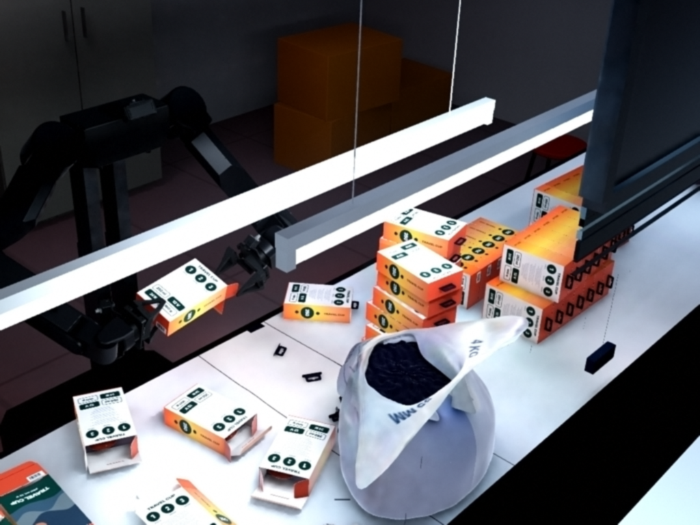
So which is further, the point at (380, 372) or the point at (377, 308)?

the point at (377, 308)

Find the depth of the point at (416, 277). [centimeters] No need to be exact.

227 cm

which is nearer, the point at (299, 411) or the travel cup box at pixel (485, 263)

the point at (299, 411)

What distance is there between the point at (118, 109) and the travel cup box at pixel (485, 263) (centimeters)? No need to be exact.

113 cm

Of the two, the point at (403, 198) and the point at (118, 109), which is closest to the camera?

the point at (403, 198)

